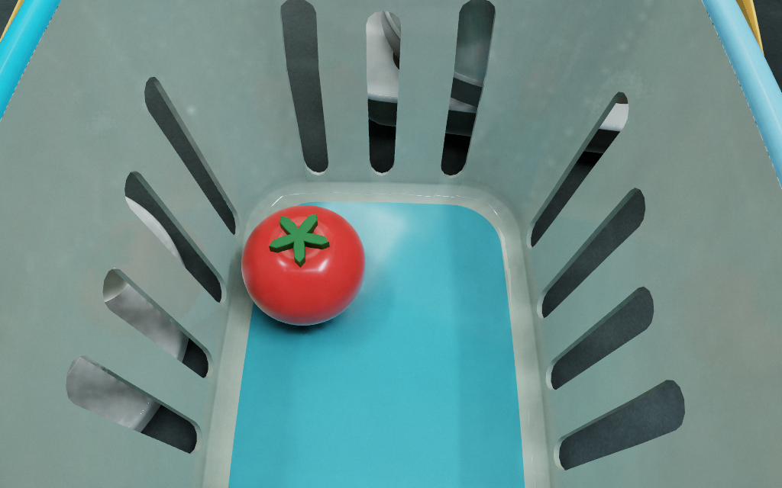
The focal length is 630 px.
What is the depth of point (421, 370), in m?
0.240
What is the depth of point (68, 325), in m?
0.156
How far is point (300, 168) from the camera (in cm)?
27.4
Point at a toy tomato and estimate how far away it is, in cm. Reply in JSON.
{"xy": [285, 256], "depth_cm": 22.1}
